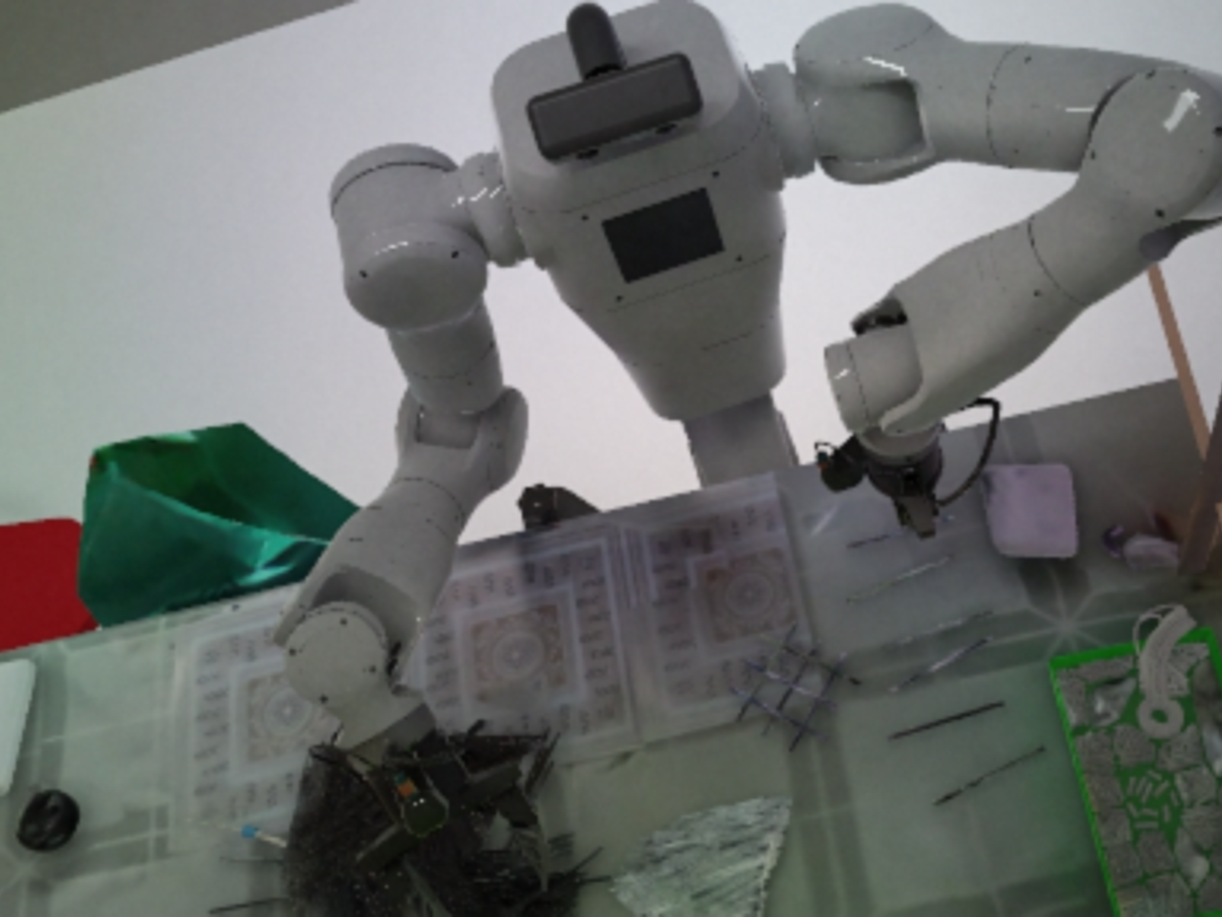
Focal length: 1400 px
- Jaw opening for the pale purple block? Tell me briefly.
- Around 0.09 m across.
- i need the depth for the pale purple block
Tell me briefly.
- Around 1.42 m.
